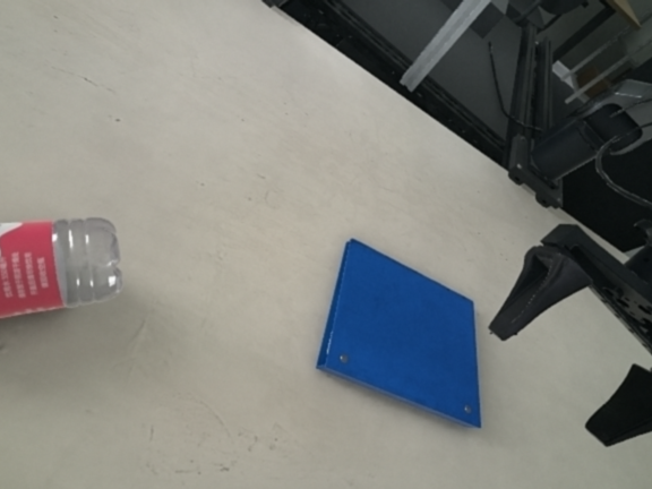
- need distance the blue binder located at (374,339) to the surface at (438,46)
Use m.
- approx. 0.516 meters
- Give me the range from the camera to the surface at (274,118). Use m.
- approx. 0.446 meters
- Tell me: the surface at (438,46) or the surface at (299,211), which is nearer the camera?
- the surface at (299,211)
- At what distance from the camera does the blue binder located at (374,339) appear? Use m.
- approx. 0.356 meters
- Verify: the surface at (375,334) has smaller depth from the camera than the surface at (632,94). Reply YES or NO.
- YES
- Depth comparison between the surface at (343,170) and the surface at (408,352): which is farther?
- the surface at (343,170)
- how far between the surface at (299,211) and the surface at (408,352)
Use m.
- approx. 0.193 meters
